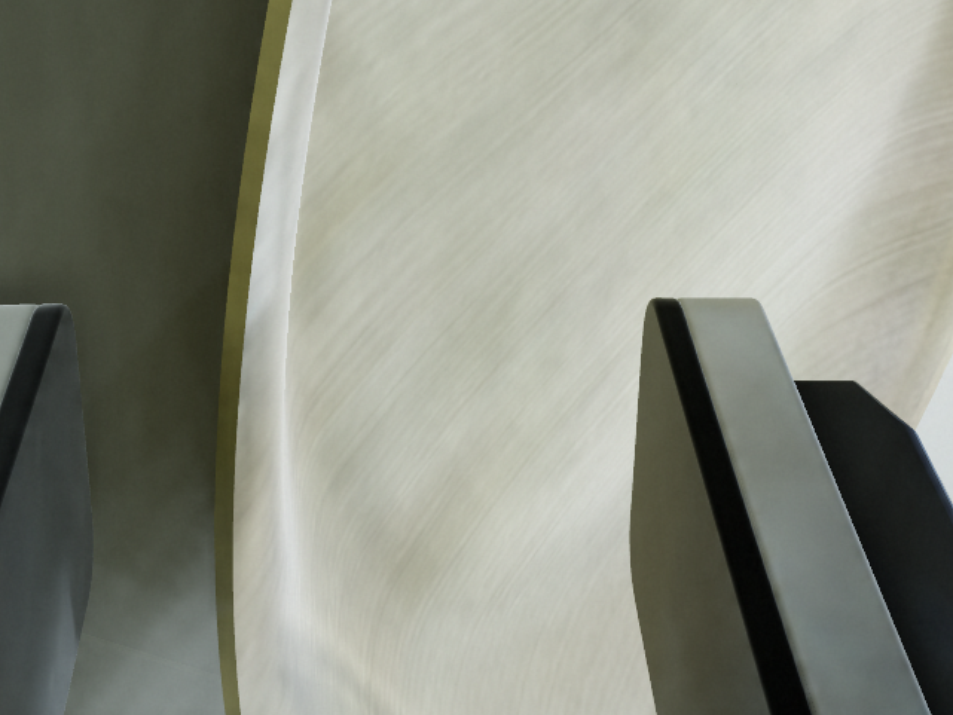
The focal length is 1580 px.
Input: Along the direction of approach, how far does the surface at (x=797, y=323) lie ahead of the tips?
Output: 13.7 cm
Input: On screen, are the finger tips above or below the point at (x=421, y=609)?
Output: above
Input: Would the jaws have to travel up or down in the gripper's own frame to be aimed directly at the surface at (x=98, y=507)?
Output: down
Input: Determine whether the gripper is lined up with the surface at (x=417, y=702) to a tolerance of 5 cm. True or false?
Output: false
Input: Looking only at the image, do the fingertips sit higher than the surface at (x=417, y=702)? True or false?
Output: true
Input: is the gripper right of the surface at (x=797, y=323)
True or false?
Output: false
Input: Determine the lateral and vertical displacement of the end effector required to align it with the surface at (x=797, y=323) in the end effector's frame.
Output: 6.9 cm to the right, 8.8 cm down
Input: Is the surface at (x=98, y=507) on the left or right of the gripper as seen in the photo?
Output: left
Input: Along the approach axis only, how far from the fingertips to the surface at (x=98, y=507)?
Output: 2.2 cm
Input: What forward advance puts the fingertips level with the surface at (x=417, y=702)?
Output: 3.8 cm
